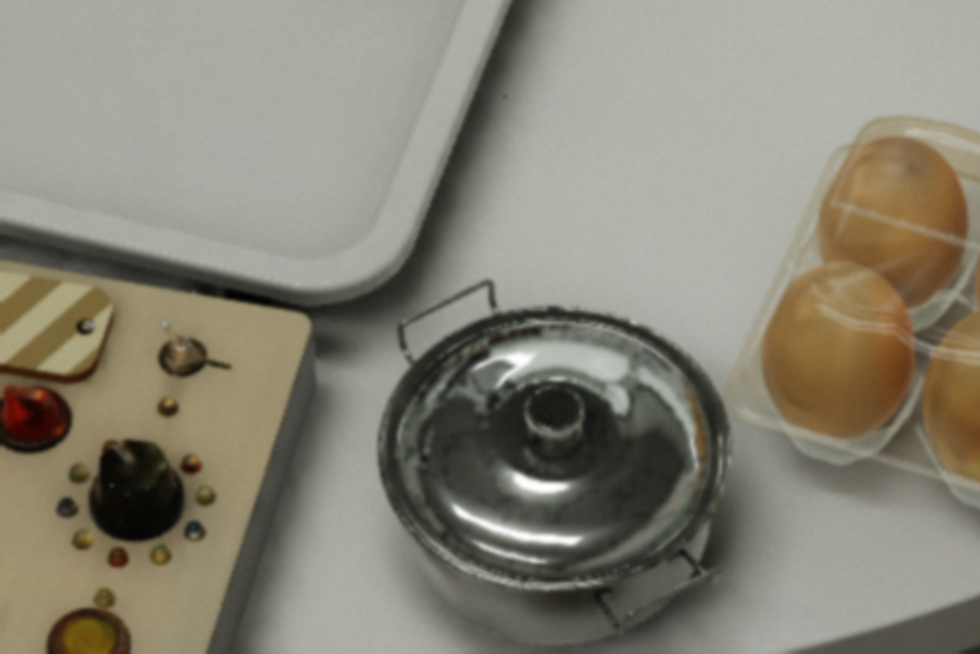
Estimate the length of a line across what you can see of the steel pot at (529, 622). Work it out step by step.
Physical size ≈ 10.1 cm
Edge pixels: (536, 643), (568, 306)
Size in pixels = sqrt((568 - 536)^2 + (643 - 306)^2) = 339 px
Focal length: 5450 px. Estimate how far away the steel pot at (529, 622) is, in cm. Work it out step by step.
Distance from the camera = focal length * physical size / size in pixels = 5450 * 10.1 / 339 = 162.4 cm
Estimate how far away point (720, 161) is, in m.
1.65
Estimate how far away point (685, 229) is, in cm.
163.2
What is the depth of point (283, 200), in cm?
163.1
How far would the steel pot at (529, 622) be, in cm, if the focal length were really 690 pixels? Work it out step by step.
Distance from the camera = focal length * physical size / size in pixels = 690 * 10.1 / 339 = 20.6 cm
